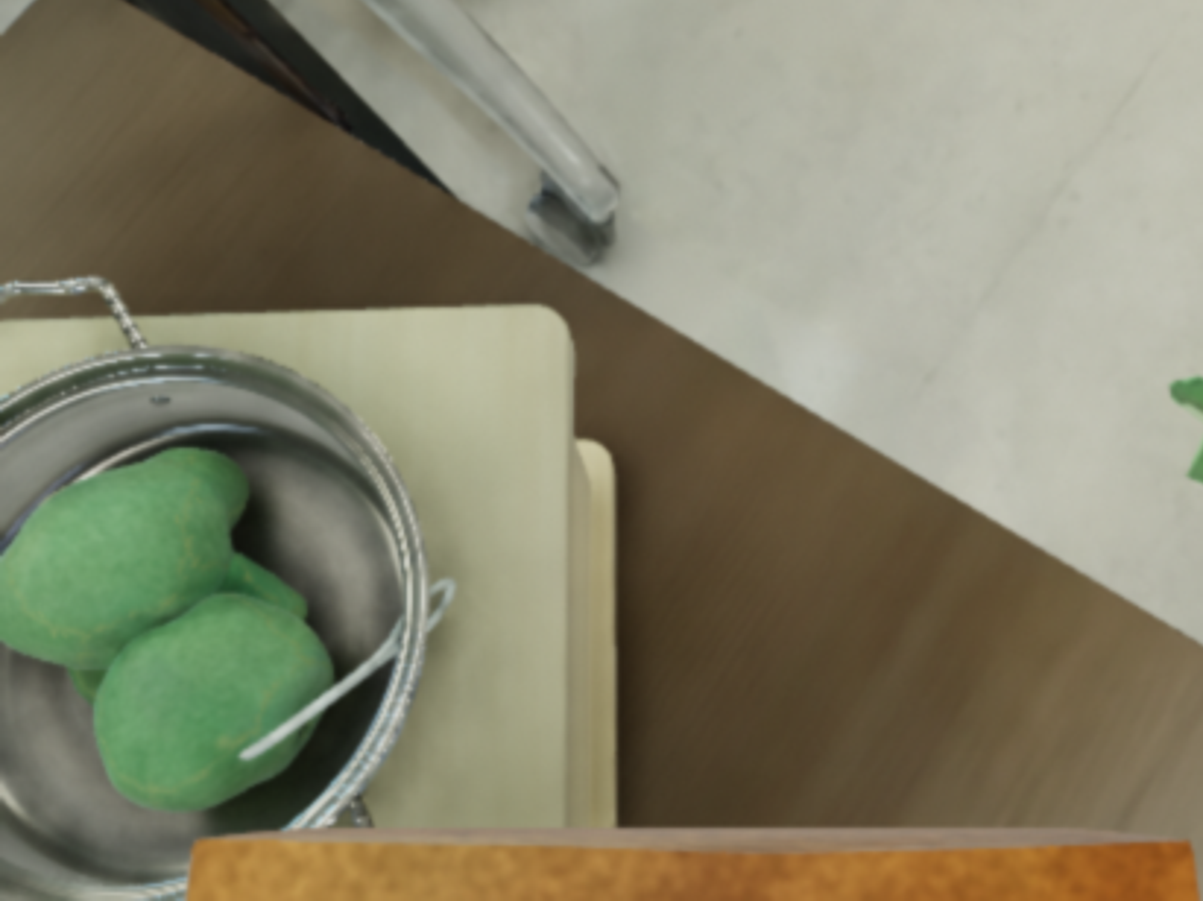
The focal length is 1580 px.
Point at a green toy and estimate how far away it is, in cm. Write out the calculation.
Pixel: (141, 598)
Edge pixels: (47, 500), (300, 747)
Apparent size = √((300 − 47)² + (747 − 500)²) = 354 px
Physical size ≈ 6.1 cm
Distance from the camera = focal length × physical size ÷ apparent size = 1580 × 6.1 ÷ 354 = 27.2 cm
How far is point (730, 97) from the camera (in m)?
1.264
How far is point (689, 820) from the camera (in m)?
0.394
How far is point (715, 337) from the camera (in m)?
1.194
